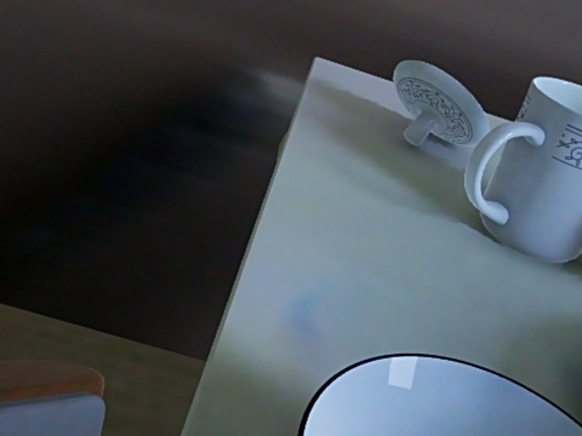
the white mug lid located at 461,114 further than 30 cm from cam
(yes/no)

yes

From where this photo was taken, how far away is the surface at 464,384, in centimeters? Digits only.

25.6

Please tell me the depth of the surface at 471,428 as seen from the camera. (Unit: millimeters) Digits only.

258

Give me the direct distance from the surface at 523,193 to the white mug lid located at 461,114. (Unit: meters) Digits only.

0.121

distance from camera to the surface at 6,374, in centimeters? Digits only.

11.4

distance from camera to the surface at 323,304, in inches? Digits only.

14.6

